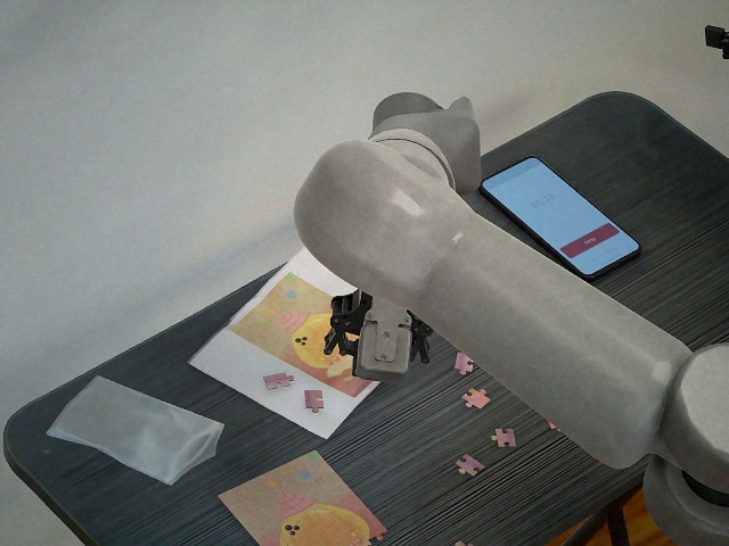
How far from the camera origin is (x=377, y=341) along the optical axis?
2366 mm

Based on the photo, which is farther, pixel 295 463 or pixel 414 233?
pixel 295 463

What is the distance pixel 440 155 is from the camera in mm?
2148

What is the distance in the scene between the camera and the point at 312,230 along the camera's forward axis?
202.4 centimetres

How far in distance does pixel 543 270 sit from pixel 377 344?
1.206 ft

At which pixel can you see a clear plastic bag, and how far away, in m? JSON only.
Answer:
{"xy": [153, 438], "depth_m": 2.510}

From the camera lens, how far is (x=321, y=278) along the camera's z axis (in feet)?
8.783

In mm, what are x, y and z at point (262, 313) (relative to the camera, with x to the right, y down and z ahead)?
(-93, 37, 2637)

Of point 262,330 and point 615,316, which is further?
point 262,330

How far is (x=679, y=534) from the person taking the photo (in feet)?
6.634

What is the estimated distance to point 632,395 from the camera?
197.9 centimetres

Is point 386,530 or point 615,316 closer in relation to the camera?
point 615,316

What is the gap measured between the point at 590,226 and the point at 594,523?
1.468 feet

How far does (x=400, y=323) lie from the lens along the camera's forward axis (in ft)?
7.789

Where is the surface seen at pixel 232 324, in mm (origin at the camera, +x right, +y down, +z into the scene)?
(-119, 47, 2621)

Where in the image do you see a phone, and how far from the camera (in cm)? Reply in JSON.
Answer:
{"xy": [543, 208], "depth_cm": 276.2}

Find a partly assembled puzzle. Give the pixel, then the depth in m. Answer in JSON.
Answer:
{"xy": [293, 506], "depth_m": 2.474}

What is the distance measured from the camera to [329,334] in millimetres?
2543

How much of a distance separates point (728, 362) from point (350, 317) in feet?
1.896

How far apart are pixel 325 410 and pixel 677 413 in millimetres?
645
